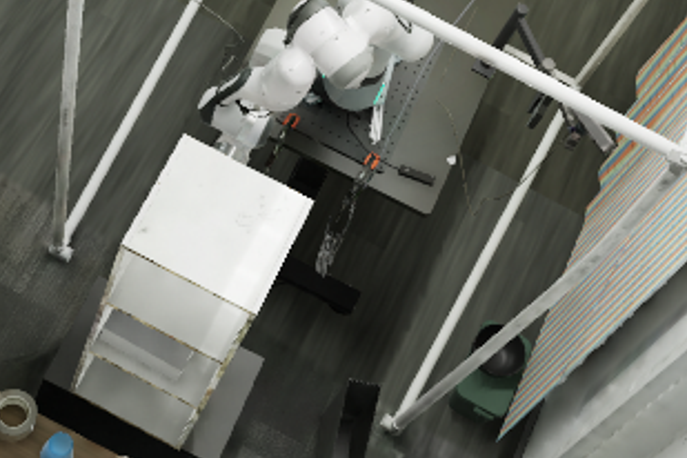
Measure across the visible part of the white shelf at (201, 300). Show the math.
True size ≈ 31.0 cm
Edges: (116, 255), (248, 326)
Apparent size = √((248 - 116)² + (326 - 255)²) = 150 px
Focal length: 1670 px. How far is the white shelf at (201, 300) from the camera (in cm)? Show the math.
Depth = focal length · true size / apparent size = 1670 · 31.0 / 150 = 345.1 cm
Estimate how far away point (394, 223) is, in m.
5.17
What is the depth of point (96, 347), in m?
3.90
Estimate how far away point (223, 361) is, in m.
3.64
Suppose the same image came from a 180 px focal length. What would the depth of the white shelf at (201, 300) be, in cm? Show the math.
Depth = focal length · true size / apparent size = 180 · 31.0 / 150 = 37.2 cm
